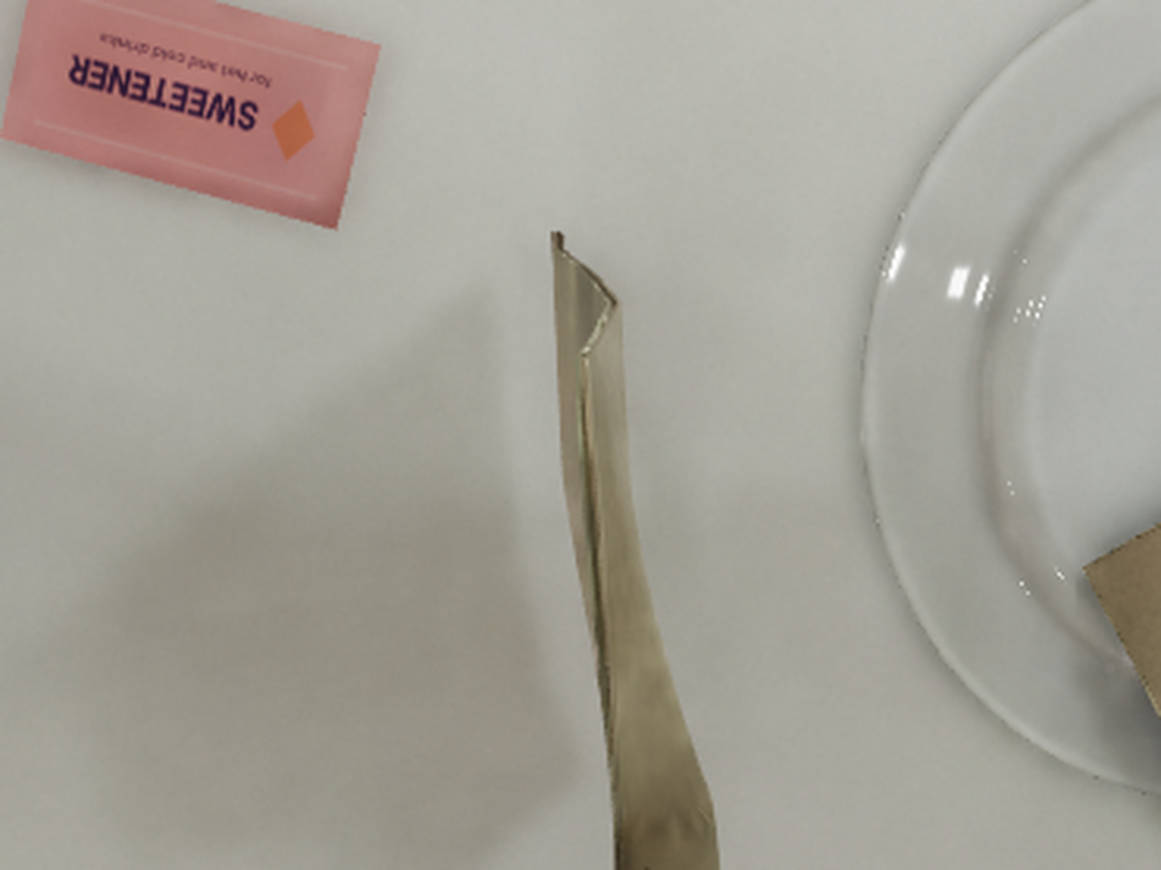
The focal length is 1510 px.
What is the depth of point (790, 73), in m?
0.304
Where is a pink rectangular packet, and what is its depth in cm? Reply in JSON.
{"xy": [158, 86], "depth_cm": 28.3}
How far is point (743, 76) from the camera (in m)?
0.303
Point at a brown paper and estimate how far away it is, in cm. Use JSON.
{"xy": [677, 852], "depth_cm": 12.0}
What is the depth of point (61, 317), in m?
0.290
